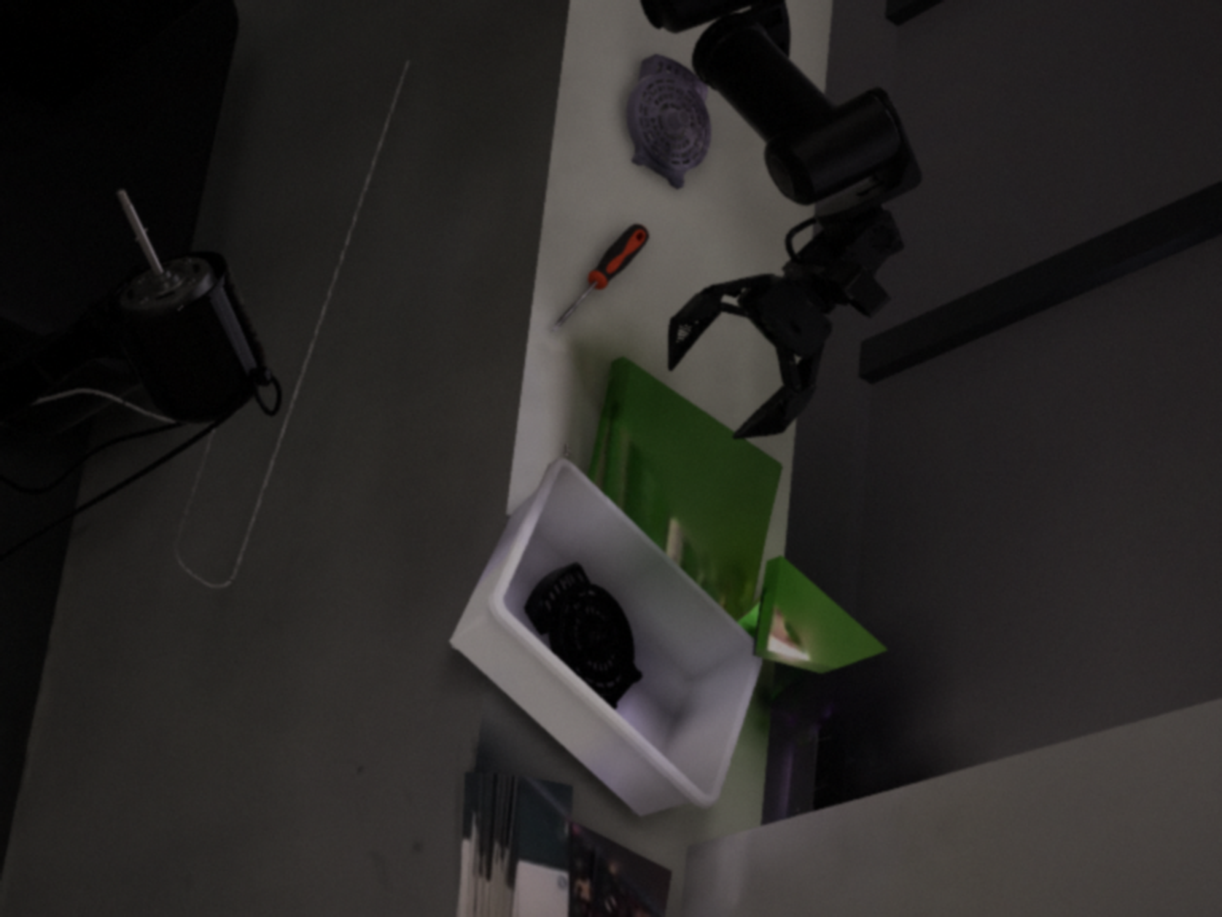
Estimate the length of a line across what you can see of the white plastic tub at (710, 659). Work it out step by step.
True span ~ 31.0 cm
Opposite edges: (498, 542), (731, 757)
Span in the image = sqrt((731 - 498)**2 + (757 - 542)**2) = 317 px
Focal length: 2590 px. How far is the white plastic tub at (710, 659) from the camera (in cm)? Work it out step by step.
Depth = focal length * true span / span in the image = 2590 * 31.0 / 317 = 253.3 cm
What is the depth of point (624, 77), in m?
2.91
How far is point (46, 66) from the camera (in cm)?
304.4
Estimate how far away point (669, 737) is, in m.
2.61
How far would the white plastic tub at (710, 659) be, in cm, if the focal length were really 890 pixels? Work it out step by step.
Depth = focal length * true span / span in the image = 890 * 31.0 / 317 = 87.0 cm
